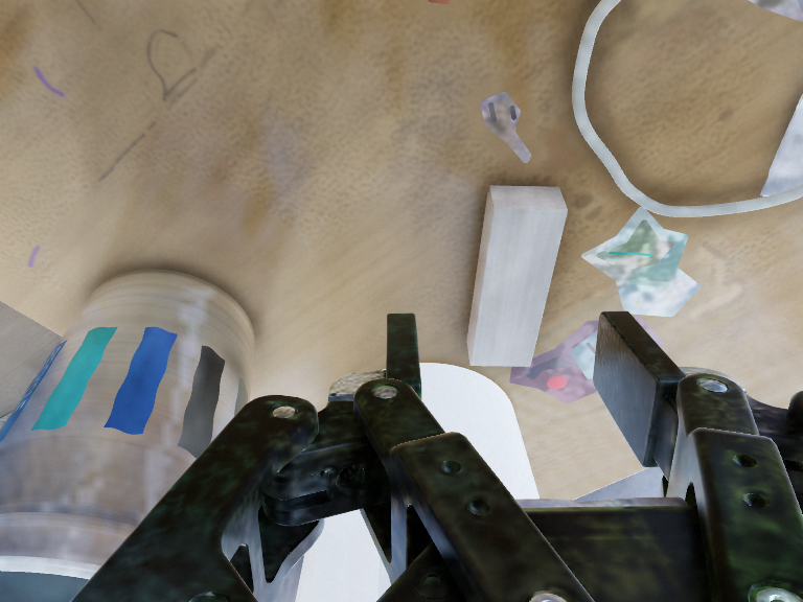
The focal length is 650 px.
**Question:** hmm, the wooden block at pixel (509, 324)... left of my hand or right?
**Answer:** From what I can see, right.

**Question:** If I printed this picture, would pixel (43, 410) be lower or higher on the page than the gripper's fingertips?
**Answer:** In the picture, pixel (43, 410) appears lower than the gripper's fingertips.

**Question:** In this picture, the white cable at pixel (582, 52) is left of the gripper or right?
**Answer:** It's right for the white cable at pixel (582, 52).

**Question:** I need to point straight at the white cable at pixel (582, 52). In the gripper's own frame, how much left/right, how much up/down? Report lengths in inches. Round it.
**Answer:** It's 1 inch to the right and 3 inches up.

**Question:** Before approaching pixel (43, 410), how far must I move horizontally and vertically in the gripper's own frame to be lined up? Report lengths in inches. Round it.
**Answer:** The in-plane displacement from the gripper axis to pixel (43, 410) amounts to 5 inches to the left and 1 inch down.

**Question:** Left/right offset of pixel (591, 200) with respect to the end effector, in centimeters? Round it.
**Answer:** Something like 4 centimeters to the right.

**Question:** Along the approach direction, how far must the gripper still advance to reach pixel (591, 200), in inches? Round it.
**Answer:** 3 inches ahead.

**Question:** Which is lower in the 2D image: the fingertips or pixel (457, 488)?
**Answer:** In the 2D image, pixel (457, 488) appears lower than the fingertips.

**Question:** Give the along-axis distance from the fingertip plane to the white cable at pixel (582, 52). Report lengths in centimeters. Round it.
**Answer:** About 5 centimeters along the axis.

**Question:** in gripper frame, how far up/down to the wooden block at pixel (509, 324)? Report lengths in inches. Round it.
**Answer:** You'd move 1 inch down.

